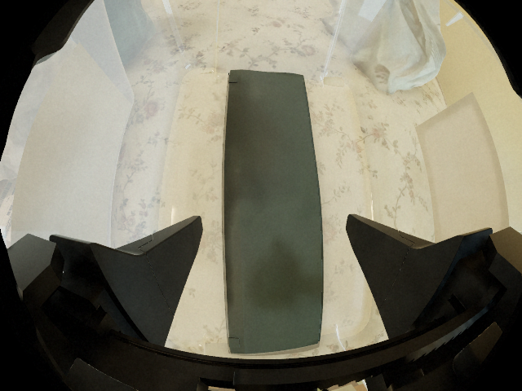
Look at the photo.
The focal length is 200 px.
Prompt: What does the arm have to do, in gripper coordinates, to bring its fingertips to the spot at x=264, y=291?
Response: left 5 mm; down 132 mm; forward 67 mm

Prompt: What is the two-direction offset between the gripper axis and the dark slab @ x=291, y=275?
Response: right 28 mm; down 119 mm

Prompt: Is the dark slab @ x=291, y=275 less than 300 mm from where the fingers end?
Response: yes

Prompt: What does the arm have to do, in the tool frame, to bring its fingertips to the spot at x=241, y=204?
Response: left 33 mm; down 37 mm; forward 117 mm

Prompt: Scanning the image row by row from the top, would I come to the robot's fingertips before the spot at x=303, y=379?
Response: yes

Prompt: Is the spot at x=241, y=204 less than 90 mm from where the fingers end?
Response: no

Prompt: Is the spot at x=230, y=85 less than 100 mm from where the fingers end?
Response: no

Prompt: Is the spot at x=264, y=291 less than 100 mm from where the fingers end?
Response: no

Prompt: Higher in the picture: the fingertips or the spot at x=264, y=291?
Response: the fingertips

